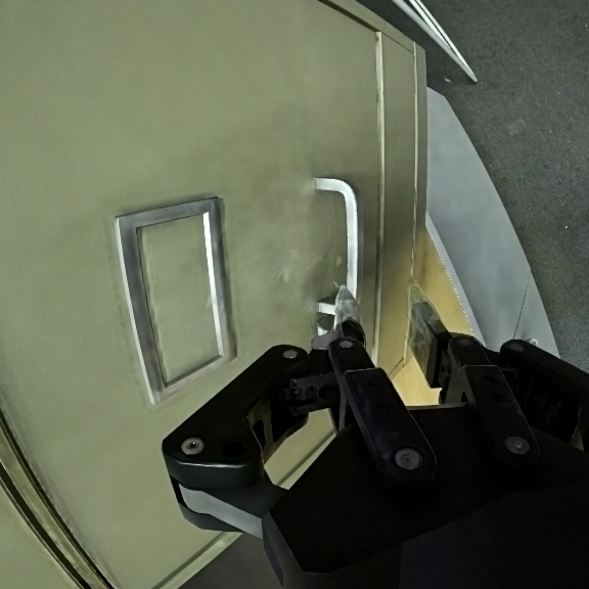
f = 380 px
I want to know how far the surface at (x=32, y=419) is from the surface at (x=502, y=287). 76.6cm.
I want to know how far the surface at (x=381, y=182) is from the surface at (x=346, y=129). 7.2cm.
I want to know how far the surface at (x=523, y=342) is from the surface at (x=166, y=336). 15.0cm.
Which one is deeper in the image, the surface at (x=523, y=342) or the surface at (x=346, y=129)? The surface at (x=346, y=129).
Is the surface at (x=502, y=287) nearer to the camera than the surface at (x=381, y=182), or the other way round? The surface at (x=381, y=182).
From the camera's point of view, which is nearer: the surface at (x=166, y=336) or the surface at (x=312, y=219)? The surface at (x=166, y=336).
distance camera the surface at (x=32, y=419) 11.9cm.
